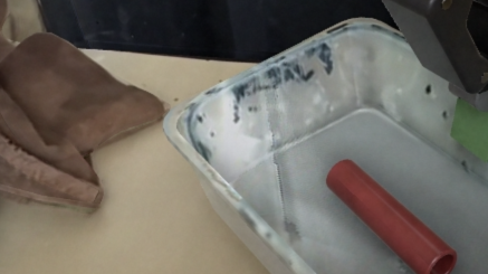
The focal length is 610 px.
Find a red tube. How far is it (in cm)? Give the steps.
Location: (404, 242)
Opposite edges: (376, 235), (404, 205)
Span in pixels = sqrt((404 - 376)^2 + (235 - 205)^2) = 41 px
Actual span: about 1.7 cm
Depth = focal length * actual span / span in pixels = 610 * 1.7 / 41 = 25.3 cm
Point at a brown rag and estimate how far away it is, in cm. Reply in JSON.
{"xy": [64, 100], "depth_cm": 39.6}
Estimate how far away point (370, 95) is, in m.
0.343
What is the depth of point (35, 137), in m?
0.382
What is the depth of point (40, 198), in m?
0.349
